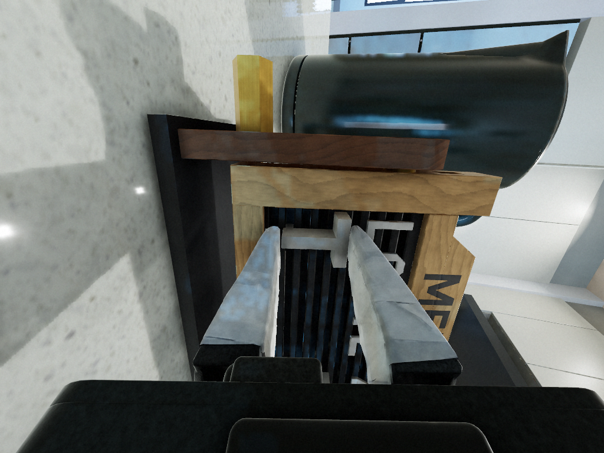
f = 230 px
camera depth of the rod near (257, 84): 10.1cm
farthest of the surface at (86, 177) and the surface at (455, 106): the surface at (455, 106)
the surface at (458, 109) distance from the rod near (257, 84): 18.5cm
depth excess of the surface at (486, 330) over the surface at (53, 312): 116.0cm
